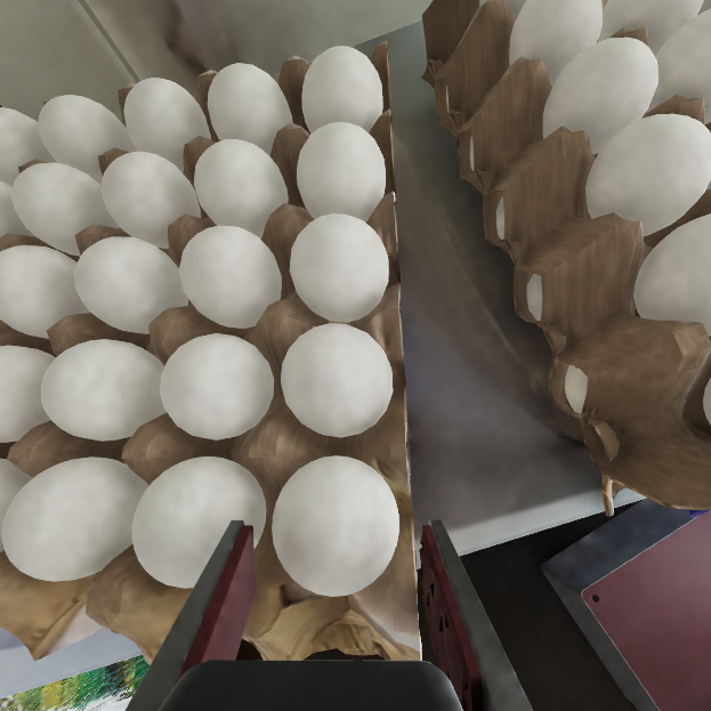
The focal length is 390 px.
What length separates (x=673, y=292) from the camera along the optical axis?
141 millimetres

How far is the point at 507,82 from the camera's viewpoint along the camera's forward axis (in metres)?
0.185

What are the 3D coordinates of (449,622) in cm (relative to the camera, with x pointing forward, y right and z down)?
(8.4, 1.9, 5.5)

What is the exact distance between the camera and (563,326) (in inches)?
7.06

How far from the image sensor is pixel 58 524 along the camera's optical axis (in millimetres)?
125

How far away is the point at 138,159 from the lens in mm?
170

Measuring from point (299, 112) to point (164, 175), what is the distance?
0.084 m

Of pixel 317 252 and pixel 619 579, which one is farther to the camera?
pixel 619 579

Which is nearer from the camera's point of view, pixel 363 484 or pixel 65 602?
pixel 363 484

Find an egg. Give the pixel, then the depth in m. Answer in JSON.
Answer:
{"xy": [339, 531], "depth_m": 0.111}

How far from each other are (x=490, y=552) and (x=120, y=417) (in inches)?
45.15

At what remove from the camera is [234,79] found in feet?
0.577

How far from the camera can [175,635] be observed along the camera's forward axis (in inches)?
3.01

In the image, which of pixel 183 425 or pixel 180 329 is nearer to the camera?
pixel 183 425

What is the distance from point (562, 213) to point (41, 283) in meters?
0.238

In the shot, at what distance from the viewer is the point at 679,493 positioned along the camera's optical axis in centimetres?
13.4

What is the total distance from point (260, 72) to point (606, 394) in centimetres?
21.4

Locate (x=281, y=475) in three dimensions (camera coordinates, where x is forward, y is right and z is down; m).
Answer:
(0.140, -0.027, 0.042)
